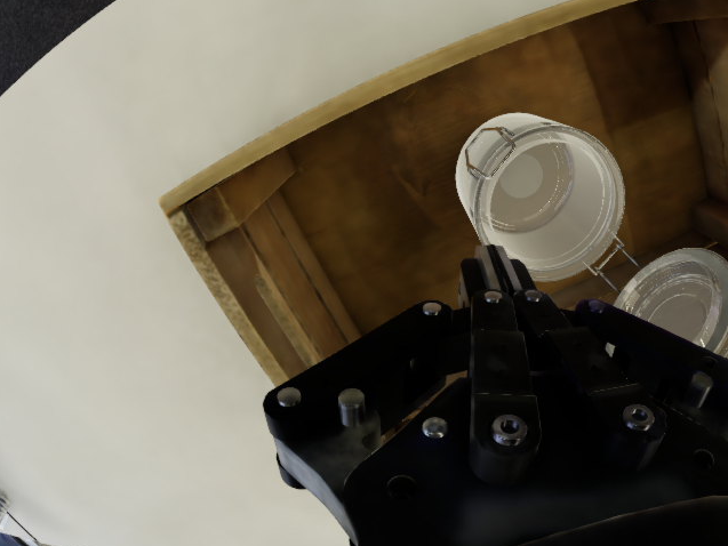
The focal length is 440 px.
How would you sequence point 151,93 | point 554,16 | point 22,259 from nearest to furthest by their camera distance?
point 554,16 → point 151,93 → point 22,259

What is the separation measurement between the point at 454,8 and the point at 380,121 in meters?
0.10

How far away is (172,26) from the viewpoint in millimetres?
275

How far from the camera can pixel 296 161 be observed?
311 mm

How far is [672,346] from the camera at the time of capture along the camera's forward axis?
3.64 inches

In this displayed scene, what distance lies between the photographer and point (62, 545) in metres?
0.72

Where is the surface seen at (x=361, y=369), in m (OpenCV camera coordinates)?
(-0.001, 0.022, 0.097)

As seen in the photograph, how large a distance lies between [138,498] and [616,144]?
74.4cm

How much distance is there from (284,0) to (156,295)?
27.9 centimetres

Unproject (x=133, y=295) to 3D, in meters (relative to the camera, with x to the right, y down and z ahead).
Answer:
(-0.223, 0.023, 0.381)

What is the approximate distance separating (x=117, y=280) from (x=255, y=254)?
0.22 metres

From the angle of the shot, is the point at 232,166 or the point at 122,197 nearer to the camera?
the point at 232,166

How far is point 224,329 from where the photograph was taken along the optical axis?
0.39 m

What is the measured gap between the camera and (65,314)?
40.1cm

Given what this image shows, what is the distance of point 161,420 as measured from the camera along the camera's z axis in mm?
454

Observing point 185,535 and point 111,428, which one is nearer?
point 111,428

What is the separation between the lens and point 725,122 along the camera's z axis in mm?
227

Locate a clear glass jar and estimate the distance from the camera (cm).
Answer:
(557,186), 29.7 cm
